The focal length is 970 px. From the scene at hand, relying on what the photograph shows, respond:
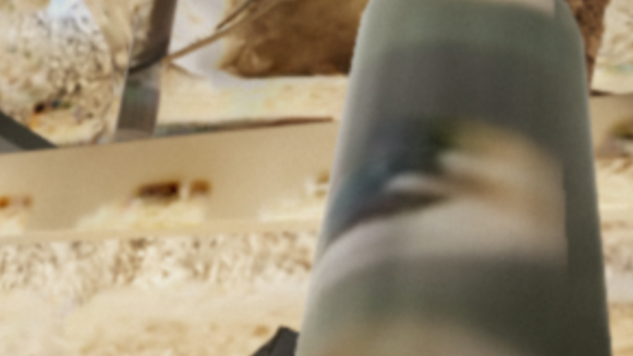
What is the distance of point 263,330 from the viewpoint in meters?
1.057

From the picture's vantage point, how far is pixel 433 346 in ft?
0.377

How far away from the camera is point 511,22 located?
176 millimetres

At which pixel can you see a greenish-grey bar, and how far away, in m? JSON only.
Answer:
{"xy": [498, 167], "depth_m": 0.141}

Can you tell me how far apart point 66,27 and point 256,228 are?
0.730 metres

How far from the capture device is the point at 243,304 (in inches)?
41.52

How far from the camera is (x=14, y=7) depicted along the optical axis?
134.2 cm

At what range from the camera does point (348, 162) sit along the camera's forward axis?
0.491ft

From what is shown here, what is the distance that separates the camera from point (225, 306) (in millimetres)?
1064

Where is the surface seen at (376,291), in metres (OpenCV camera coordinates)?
(0.008, 0.014, 0.123)

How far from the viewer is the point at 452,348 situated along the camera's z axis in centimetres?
11.4

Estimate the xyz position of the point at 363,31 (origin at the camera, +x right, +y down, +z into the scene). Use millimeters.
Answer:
(9, -28, 188)
